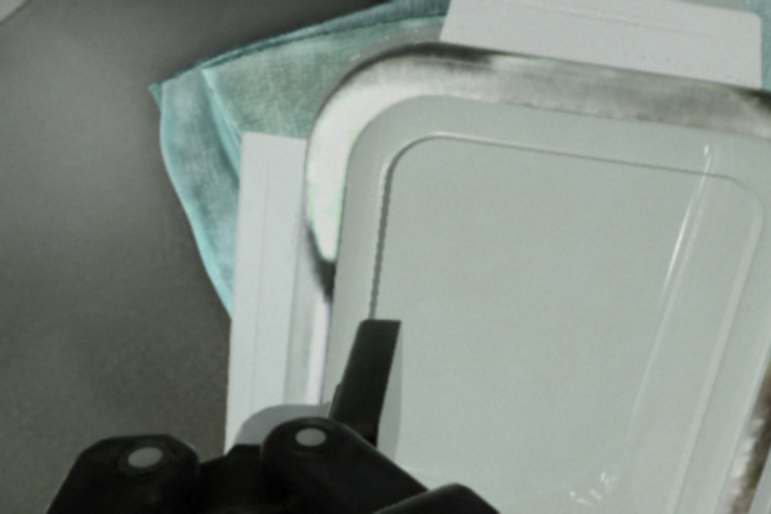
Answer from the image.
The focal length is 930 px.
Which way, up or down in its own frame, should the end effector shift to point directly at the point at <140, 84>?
up

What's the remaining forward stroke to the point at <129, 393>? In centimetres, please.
around 14.7 centimetres

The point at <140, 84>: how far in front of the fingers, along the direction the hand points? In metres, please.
around 0.141 metres

